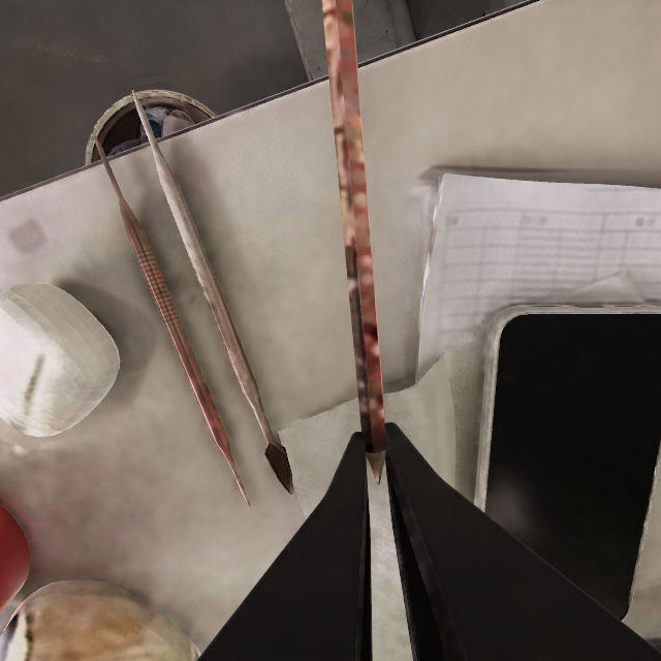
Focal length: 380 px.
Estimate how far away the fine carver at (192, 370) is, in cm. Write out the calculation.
Actual span ≈ 15.9 cm
Edges: (94, 136), (250, 506)
Span in pixels = √((250 - 94)² + (506 - 136)²) = 402 px
Distance = focal length × actual span / span in pixels = 380 × 15.9 / 402 = 15.0 cm
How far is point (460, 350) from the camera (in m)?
0.154
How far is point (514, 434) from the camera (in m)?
0.151
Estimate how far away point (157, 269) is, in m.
0.149
